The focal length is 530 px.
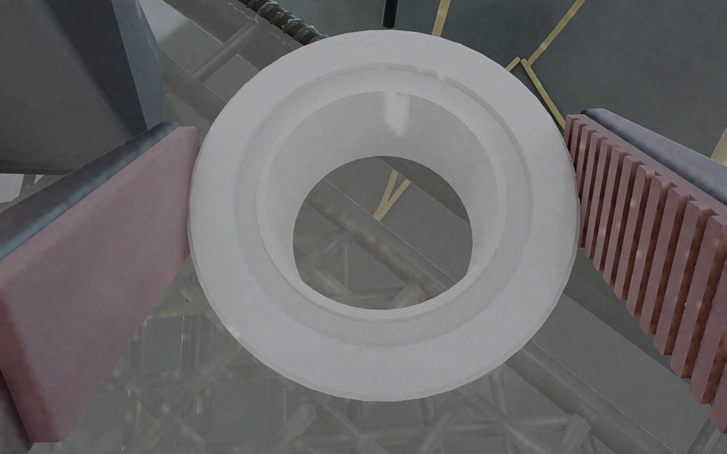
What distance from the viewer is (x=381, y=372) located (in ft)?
0.269

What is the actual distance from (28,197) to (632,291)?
78 millimetres

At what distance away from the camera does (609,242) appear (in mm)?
78

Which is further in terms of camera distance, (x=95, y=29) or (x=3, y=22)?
(x=95, y=29)

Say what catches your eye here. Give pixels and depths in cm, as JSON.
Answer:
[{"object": "white tape roll", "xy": [244, 173], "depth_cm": 9.5}]

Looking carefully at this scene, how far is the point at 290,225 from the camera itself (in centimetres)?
11.5

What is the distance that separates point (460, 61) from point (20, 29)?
14.6 centimetres

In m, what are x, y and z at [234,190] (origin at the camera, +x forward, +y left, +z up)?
(0.093, 0.023, 0.006)

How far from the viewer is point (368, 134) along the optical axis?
113mm

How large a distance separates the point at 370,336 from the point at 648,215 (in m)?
0.044

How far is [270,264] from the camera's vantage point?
9.0 cm

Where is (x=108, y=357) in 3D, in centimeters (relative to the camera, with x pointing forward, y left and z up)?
(6.4, 3.1, -1.6)

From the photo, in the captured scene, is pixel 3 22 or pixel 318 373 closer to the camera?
pixel 318 373

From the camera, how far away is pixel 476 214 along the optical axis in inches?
4.33

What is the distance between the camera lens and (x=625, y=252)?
7.3 centimetres

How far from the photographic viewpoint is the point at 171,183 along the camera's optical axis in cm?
8.5

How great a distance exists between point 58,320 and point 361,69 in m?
0.067

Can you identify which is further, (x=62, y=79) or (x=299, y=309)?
(x=62, y=79)
